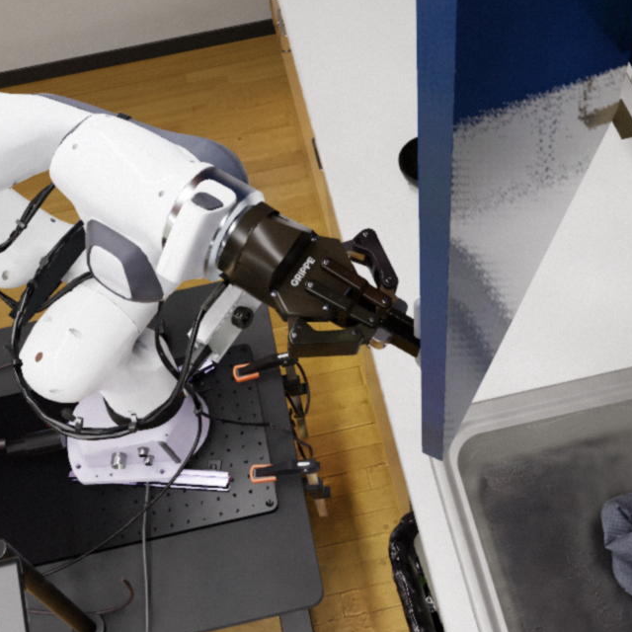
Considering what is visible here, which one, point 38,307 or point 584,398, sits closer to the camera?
point 38,307

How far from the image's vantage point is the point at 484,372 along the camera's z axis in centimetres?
80.4

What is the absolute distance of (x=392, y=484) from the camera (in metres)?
2.287

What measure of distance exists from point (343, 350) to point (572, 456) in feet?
2.883

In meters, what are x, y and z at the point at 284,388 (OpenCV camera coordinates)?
(-0.053, 0.125, 1.577)

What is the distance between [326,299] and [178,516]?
0.778 meters

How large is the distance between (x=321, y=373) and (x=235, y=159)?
1620 millimetres

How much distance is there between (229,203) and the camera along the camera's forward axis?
72.6cm

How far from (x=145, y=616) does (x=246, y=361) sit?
1.414 feet

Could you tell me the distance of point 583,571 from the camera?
1.400 meters

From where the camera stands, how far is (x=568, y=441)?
1.485 metres

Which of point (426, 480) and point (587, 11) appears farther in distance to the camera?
point (426, 480)

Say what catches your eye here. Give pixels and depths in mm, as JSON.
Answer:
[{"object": "cupboard door", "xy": [505, 136], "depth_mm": 545}]

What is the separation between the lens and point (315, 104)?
1.815 metres

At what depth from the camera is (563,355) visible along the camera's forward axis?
1.460 metres

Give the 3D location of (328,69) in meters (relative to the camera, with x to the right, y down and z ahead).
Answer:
(0.025, -0.506, 1.865)

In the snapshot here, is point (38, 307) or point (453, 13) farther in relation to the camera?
point (38, 307)

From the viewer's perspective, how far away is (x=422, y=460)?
4.550 feet
